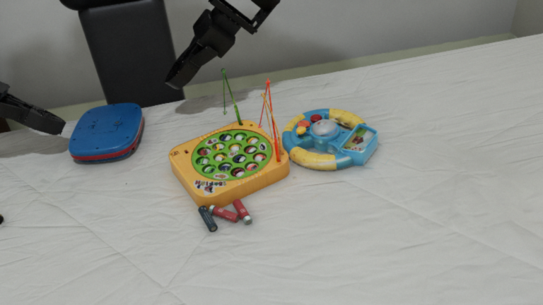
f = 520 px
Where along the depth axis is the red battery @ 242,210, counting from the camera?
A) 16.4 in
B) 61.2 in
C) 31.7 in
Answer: C) 31.7 in
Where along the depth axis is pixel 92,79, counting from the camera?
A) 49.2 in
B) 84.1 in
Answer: B) 84.1 in
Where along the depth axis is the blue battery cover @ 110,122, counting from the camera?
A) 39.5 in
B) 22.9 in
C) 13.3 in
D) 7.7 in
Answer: A) 39.5 in
